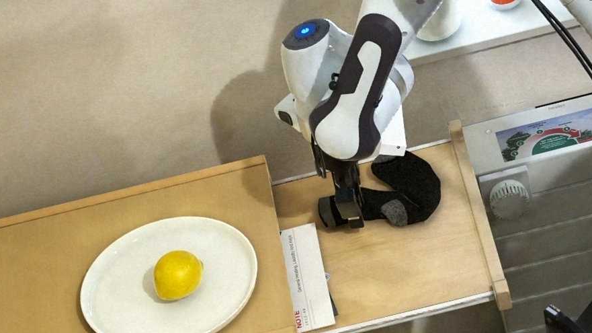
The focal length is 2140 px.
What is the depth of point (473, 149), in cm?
336.8
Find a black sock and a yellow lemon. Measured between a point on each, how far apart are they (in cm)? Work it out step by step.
Black sock: pixel (396, 172), depth ≈ 322.3 cm
Yellow lemon: pixel (168, 283), depth ≈ 304.3 cm
Gap across the image ≈ 37.4 cm
Depth gap = 322.3 − 304.3 = 18.0 cm
Straight-line distance = √(gap across the image² + depth gap²) = √(37.4² + 18.0²) = 41.5 cm
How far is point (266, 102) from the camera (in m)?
3.34
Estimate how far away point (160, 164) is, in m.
3.40
